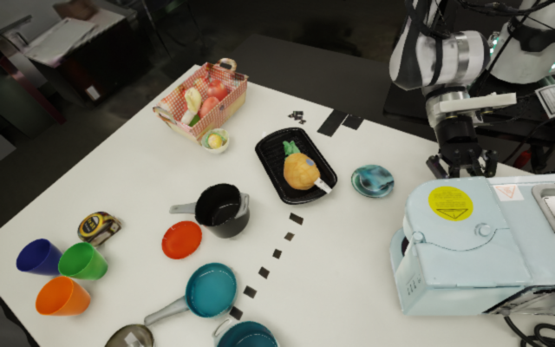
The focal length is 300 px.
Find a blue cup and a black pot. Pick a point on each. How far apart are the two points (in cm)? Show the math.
Blue cup: pixel (31, 260), depth ≈ 71.5 cm
Black pot: pixel (227, 210), depth ≈ 76.8 cm
Offset across the image ≈ 46.9 cm
Depth offset = 76.8 − 71.5 = 5.3 cm
Straight-line distance = √(offset across the image² + depth offset²) = √(46.9² + 5.3²) = 47.2 cm
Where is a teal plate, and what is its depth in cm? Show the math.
Location: (368, 181)
Opposite edges: (351, 181), (393, 181)
Apparent size = 393 − 351 = 42 px
Actual size ≈ 10.3 cm
Depth = focal length × actual size ÷ apparent size = 300 × 10.3 ÷ 42 = 73.6 cm
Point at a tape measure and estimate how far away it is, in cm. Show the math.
Location: (96, 235)
Opposite edges: (88, 216), (107, 239)
Apparent size = √((107 − 88)² + (239 − 216)²) = 30 px
Actual size ≈ 7.7 cm
Depth = focal length × actual size ÷ apparent size = 300 × 7.7 ÷ 30 = 77.0 cm
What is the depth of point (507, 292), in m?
0.425
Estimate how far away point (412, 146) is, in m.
0.815
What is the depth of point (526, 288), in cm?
49.2
